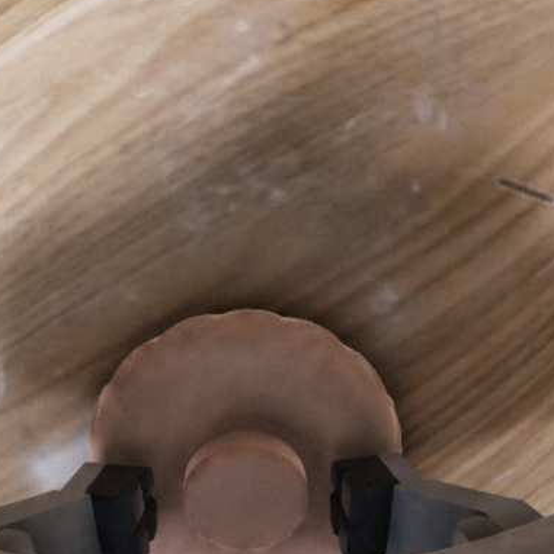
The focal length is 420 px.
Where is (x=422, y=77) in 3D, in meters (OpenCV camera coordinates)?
(0.043, -0.056, 0.105)

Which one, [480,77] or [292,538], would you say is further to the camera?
[480,77]

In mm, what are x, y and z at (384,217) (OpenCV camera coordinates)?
(28, -15, 104)

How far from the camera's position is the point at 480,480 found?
0.354 ft

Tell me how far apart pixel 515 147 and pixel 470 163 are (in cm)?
1.9

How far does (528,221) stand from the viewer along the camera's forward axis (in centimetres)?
10.8

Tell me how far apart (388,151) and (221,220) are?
4.7cm

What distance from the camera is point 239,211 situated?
10.1 centimetres

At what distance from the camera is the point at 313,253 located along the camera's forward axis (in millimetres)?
103

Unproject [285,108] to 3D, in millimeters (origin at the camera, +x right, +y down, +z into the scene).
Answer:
(3, -43, 102)

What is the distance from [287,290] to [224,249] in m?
0.018

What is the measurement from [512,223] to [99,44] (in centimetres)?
12.9

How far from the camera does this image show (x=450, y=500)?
0.194 feet

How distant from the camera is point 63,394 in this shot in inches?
3.84

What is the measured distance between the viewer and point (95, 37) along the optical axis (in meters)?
0.097

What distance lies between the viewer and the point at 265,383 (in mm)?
85

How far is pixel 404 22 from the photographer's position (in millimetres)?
105

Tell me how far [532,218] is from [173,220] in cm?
10.3
